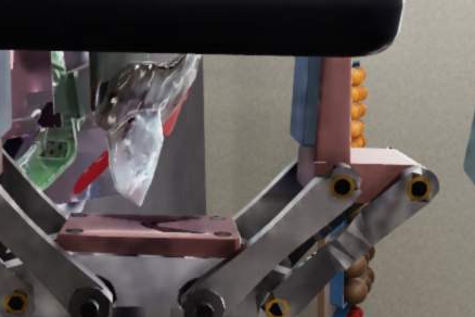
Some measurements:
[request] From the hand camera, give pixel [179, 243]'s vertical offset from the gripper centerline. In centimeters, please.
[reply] 7.2 centimeters down in the wrist view.
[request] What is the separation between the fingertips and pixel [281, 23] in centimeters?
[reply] 2.3 centimeters away.
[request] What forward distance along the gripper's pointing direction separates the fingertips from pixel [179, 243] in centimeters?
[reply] Pixel [179, 243] is 7.1 centimeters ahead.
